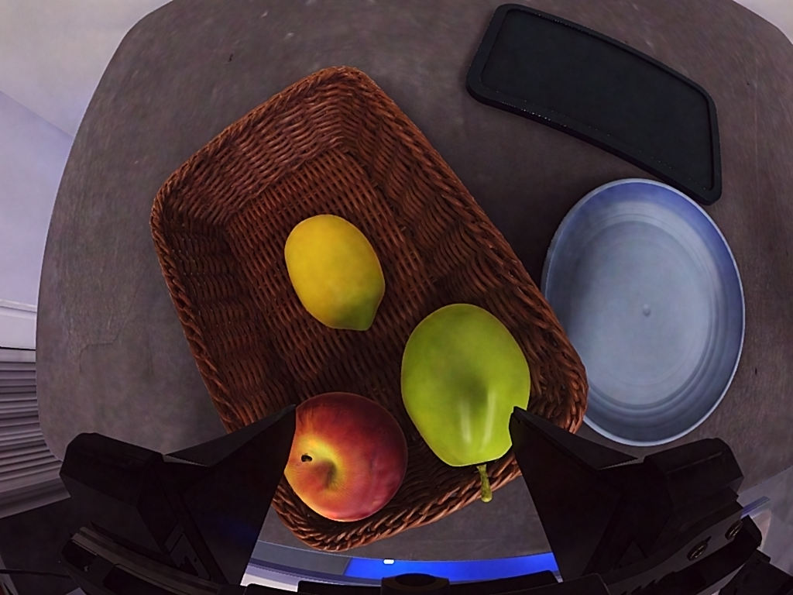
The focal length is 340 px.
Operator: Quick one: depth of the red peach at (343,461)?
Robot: ~15.4 centimetres
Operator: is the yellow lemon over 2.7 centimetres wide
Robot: yes
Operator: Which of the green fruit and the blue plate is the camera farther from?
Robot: the blue plate
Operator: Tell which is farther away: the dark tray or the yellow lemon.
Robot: the dark tray
